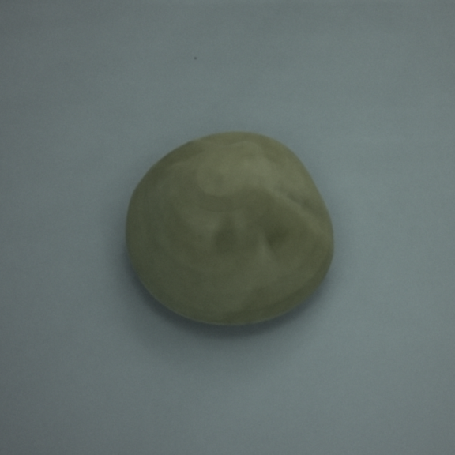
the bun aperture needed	5.9 centimeters.
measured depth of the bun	51.7 centimeters.
